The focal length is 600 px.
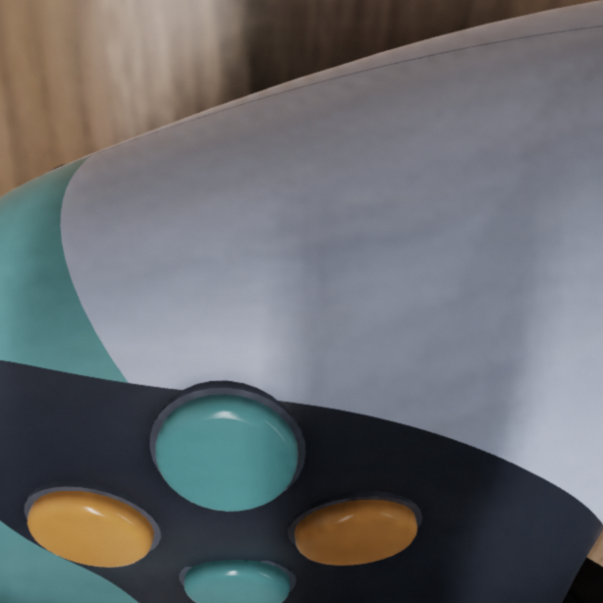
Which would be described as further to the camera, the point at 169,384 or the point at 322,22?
the point at 322,22

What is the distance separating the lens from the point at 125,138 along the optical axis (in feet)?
0.34

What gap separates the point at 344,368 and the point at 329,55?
7.4 cm

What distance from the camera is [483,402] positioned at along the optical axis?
0.116 feet

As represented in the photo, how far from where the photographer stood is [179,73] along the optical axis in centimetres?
9.6

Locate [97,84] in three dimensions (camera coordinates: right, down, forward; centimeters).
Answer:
(-3.3, -3.5, 9.7)

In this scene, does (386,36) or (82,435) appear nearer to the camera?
(82,435)

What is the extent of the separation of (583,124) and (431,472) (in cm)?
2.3

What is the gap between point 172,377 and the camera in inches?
1.36

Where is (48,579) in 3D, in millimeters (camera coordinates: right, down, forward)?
(-22, 24, 51)

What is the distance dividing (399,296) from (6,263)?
2.4cm

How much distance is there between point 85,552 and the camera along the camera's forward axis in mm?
41

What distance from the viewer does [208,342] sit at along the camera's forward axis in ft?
0.11

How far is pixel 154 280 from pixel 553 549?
39 mm

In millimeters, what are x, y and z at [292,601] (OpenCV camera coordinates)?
(-1, 25, 51)

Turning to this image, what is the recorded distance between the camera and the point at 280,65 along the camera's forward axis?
9.6 centimetres

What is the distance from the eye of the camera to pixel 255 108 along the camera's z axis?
4.1 centimetres

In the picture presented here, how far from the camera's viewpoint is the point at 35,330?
3.6 centimetres

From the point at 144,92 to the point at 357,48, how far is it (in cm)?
3.5

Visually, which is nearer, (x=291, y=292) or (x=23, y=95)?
(x=291, y=292)
